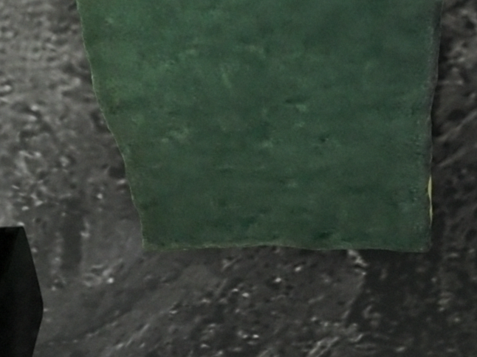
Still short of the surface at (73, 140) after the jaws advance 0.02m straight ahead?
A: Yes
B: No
A
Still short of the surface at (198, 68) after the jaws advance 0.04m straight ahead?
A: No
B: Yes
A
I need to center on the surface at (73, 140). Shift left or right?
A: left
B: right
A
